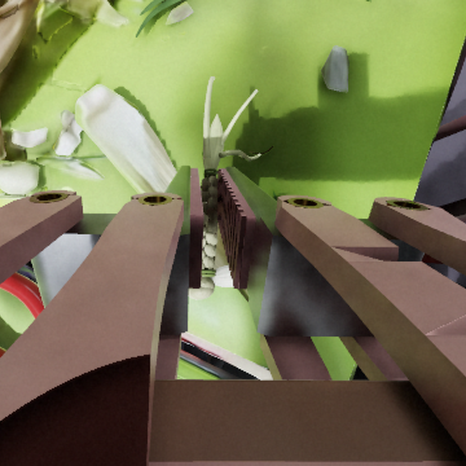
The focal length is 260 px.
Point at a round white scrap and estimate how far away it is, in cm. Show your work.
Position in the image: (18, 180)
Endpoints: (15, 162), (15, 193)
Apparent size = 193 - 162 = 31 px
Actual size ≈ 2.2 cm
Distance from the camera = focal length × actual size / apparent size = 260 × 2.2 / 31 = 18.5 cm
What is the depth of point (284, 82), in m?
0.194
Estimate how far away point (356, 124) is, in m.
0.189
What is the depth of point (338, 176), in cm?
18.3
